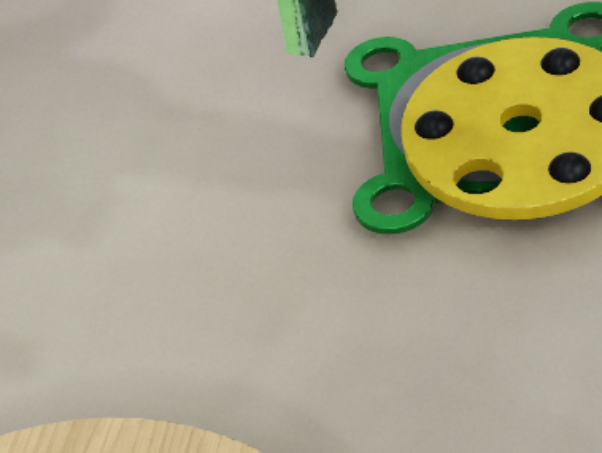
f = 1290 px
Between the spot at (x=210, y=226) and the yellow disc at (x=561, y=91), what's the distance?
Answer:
About 121 mm
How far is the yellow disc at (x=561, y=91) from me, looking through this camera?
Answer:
About 417 mm
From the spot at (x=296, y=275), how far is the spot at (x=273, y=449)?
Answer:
About 65 mm
